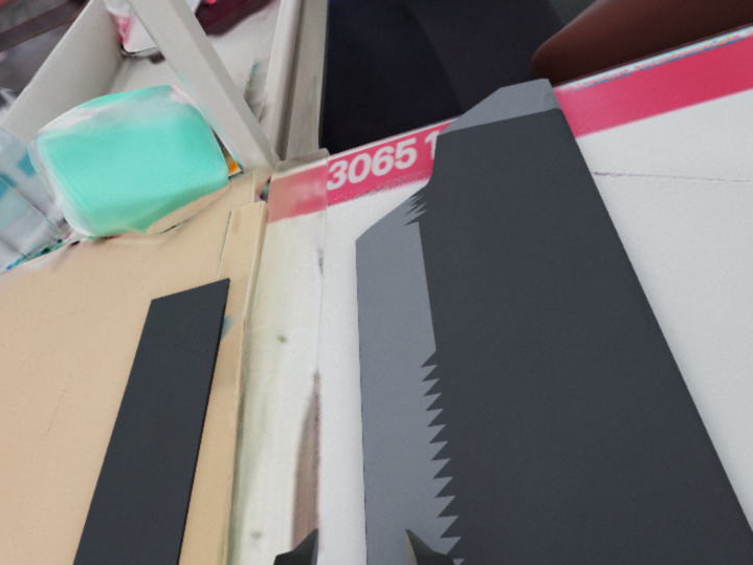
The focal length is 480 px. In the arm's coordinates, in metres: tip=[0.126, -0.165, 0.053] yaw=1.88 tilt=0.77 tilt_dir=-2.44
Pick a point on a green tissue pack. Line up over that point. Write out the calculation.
Green tissue pack: at (140, 163)
Where the gripper would land: (395, 555)
Error right in the image: about -0.206 m
Error up in the image: about 0.329 m
Image right, in the arm's axes = (cos(yaw), sin(yaw)) = (cos(1.88), sin(1.88)) = (-0.304, 0.953)
Image up, in the arm's axes = (-sin(yaw), cos(yaw)) = (-0.953, -0.304)
Move = error right * image right + error up * image up = -0.206 * (-0.304, 0.953) + 0.329 * (-0.953, -0.304) = (-0.251, -0.296) m
Goal = tip + move = (0.126, -0.165) + (-0.251, -0.296) = (-0.125, -0.461) m
Distance to move = sqrt((-0.251)^2 + (-0.296)^2) = 0.388 m
Lined up already (within 0.02 m)? 0.388 >= 0.02, so no
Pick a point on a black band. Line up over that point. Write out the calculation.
Black band: at (183, 360)
Where the gripper would land: (395, 555)
Error right in the image: about -0.159 m
Error up in the image: about 0.145 m
Image right, in the arm's axes = (cos(yaw), sin(yaw)) = (cos(1.88), sin(1.88)) = (-0.304, 0.953)
Image up, in the arm's axes = (-sin(yaw), cos(yaw)) = (-0.953, -0.304)
Move = error right * image right + error up * image up = -0.159 * (-0.304, 0.953) + 0.145 * (-0.953, -0.304) = (-0.090, -0.196) m
Goal = tip + move = (0.126, -0.165) + (-0.090, -0.196) = (0.036, -0.361) m
Distance to move = sqrt((-0.090)^2 + (-0.196)^2) = 0.216 m
Lined up already (within 0.02 m)? 0.216 >= 0.02, so no
